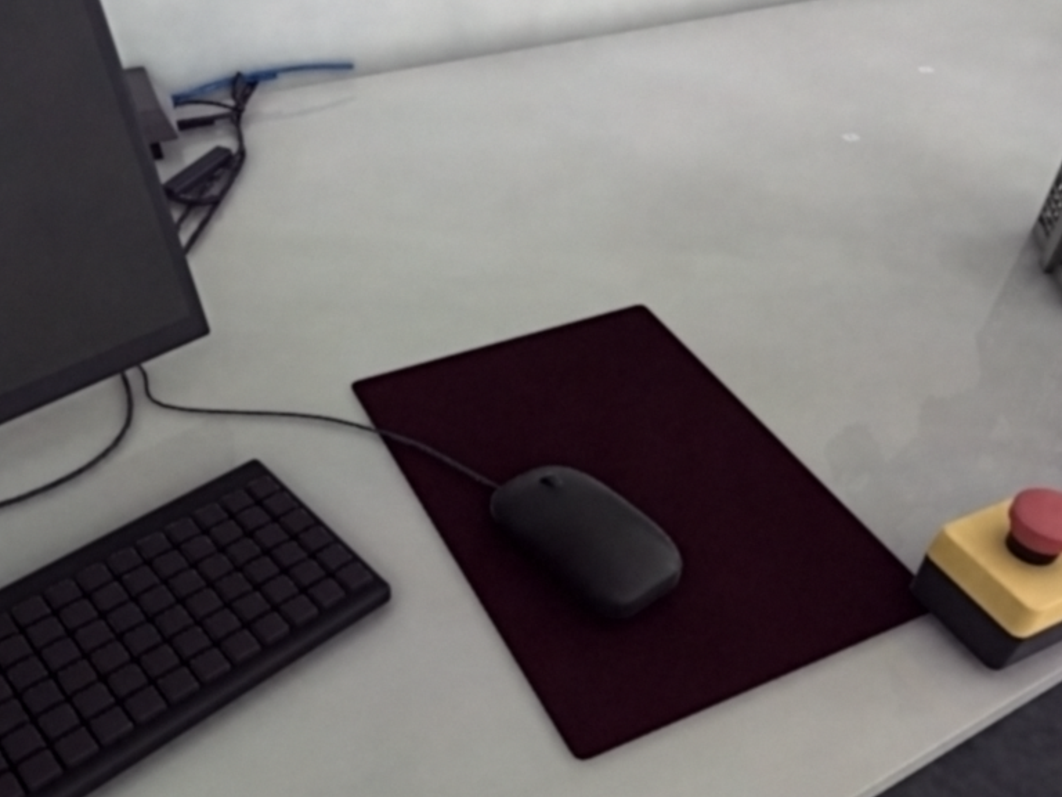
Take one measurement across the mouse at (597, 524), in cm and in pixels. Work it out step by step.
Actual span: about 6.2 cm
Opposite edges: (554, 572), (621, 498)
Apparent span = sqrt((621 - 554)^2 + (572 - 498)^2) = 100 px
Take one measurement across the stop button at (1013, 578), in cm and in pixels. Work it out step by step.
Actual span: about 8.6 cm
Opposite edges: (979, 510), (1047, 647)
Apparent span = sqrt((1047 - 979)^2 + (647 - 510)^2) = 153 px
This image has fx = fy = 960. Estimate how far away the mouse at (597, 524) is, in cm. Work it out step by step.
Depth = focal length * actual span / apparent span = 960 * 6.2 / 100 = 59.5 cm
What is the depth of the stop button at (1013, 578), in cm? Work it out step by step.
Depth = focal length * actual span / apparent span = 960 * 8.6 / 153 = 54.0 cm
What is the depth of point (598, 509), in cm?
56.9
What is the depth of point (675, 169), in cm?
96.5
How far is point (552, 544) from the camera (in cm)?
56.9
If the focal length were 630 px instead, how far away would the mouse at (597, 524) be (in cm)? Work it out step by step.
Depth = focal length * actual span / apparent span = 630 * 6.2 / 100 = 39.1 cm
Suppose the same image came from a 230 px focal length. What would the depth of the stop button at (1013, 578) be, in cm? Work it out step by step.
Depth = focal length * actual span / apparent span = 230 * 8.6 / 153 = 12.9 cm
